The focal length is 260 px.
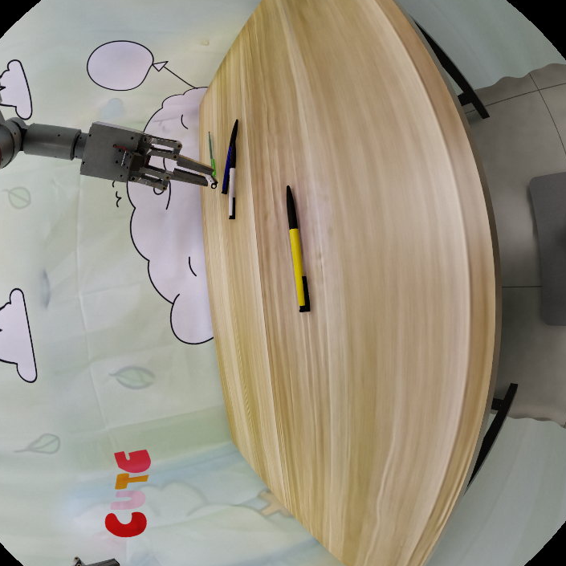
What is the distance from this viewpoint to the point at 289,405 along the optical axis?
330 millimetres

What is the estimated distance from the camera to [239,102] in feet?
1.235

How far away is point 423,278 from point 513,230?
29.38 inches

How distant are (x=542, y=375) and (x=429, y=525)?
0.754m

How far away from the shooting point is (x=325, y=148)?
0.224 m

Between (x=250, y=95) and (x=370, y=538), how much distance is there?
0.656m

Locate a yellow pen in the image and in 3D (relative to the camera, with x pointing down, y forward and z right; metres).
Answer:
(292, 216), at (-0.072, 0.271, 0.011)

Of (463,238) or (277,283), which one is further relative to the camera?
(277,283)

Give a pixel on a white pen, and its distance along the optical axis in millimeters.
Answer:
(233, 150), 395 millimeters

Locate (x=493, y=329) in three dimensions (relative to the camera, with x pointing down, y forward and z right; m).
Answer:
(0.026, 0.116, 0.126)

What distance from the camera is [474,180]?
0.382 feet

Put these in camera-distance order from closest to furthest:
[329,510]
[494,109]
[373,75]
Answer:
[373,75]
[329,510]
[494,109]

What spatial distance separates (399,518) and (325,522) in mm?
176

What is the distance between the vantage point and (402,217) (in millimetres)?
167

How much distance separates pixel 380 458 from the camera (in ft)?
0.628

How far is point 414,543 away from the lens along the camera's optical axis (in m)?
0.137

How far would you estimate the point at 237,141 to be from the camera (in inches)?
15.59

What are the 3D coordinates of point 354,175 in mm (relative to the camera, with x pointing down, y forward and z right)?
(-91, 200, 61)

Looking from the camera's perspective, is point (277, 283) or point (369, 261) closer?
point (369, 261)
